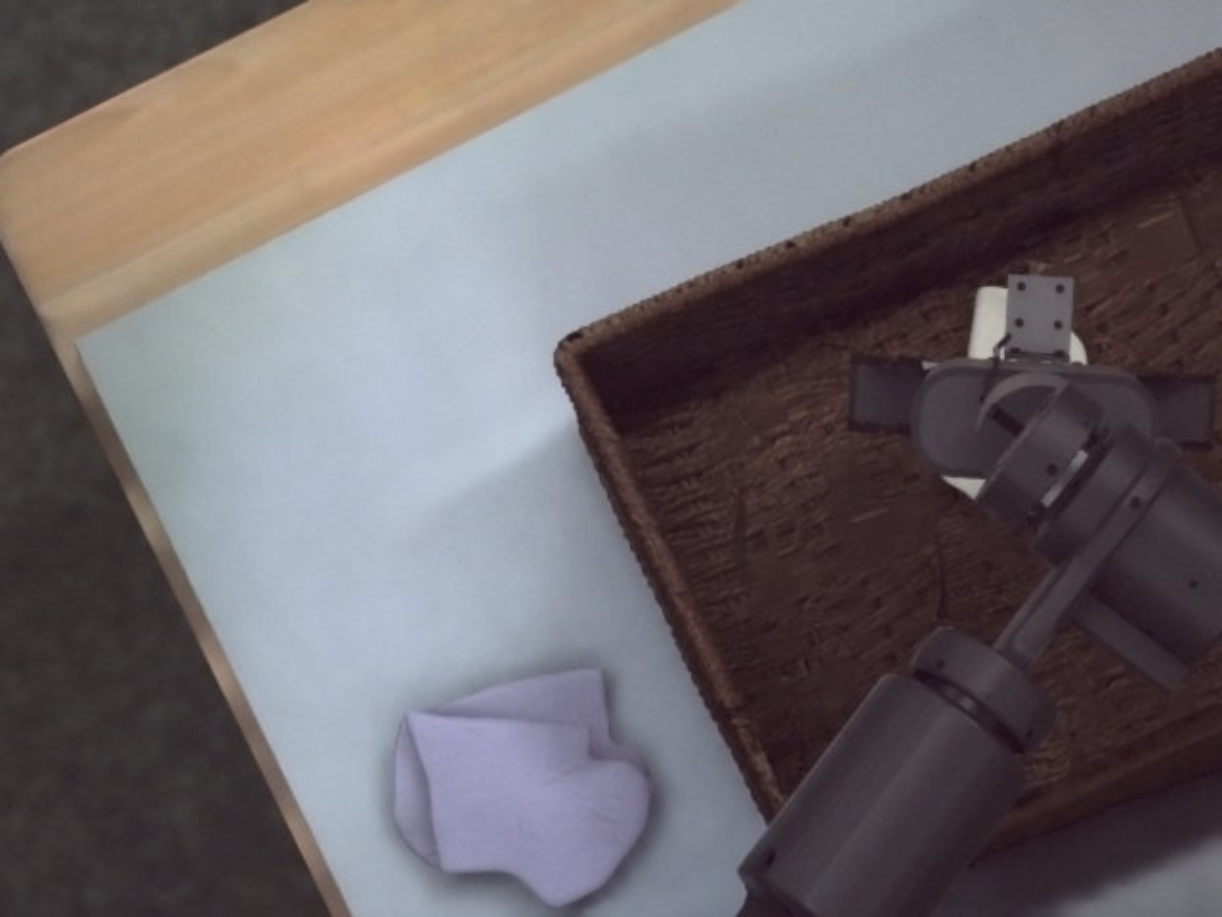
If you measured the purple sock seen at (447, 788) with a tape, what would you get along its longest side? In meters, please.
0.11
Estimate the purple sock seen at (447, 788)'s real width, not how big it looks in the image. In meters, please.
0.07
